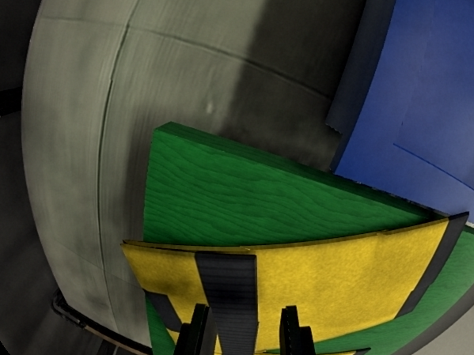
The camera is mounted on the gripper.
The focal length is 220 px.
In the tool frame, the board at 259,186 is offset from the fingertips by 7 millimetres to the right, 70 millimetres up and 22 millimetres forward.
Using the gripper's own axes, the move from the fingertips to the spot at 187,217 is 30 millimetres to the left, 53 millimetres up and 23 millimetres forward.
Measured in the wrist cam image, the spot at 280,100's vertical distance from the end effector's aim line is 107 millimetres up.
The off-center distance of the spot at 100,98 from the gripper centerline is 134 millimetres to the left.
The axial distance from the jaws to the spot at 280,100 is 94 millimetres.
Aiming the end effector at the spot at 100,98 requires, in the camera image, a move up.
